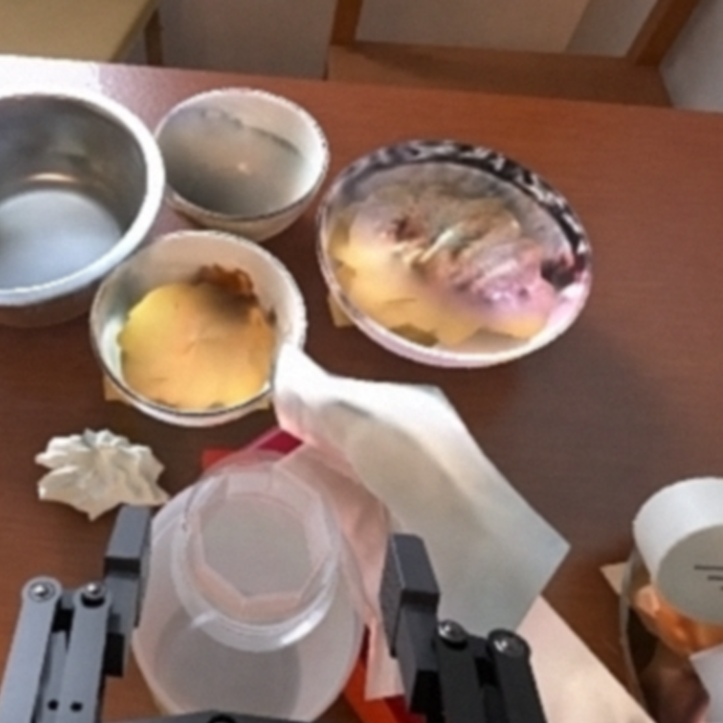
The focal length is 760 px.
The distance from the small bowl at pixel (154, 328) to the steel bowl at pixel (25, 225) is 14 cm.
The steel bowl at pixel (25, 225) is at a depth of 47 cm.
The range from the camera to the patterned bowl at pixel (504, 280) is 46 cm.
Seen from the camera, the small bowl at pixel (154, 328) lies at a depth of 41 cm.
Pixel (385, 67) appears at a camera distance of 104 cm.
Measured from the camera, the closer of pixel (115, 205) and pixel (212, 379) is pixel (212, 379).
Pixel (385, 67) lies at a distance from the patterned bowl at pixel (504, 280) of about 69 cm.
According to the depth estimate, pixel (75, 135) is 46 cm from the camera.
